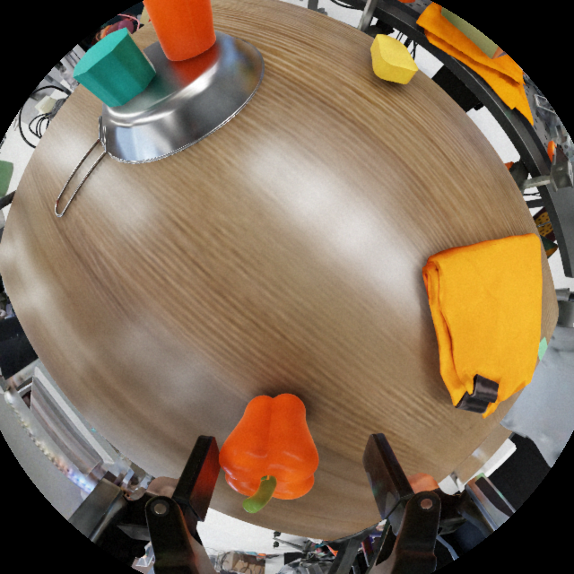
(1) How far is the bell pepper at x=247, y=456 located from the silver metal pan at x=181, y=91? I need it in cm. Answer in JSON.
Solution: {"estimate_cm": 18.2}
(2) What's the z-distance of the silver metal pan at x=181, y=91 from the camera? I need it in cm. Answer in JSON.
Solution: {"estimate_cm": 7.8}
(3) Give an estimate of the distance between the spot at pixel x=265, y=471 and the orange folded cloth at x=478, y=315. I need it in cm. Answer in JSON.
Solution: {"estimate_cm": 14.8}
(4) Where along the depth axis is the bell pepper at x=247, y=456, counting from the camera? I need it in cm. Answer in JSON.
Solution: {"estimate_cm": 7.0}
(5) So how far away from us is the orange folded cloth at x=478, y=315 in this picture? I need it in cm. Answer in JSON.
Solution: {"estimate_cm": 10.3}
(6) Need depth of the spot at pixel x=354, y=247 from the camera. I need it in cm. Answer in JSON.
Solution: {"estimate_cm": 11.4}
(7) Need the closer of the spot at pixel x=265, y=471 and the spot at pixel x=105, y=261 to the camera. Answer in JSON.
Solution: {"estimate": "spot at pixel x=265, y=471"}
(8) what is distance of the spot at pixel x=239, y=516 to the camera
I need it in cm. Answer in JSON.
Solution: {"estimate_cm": 14.4}
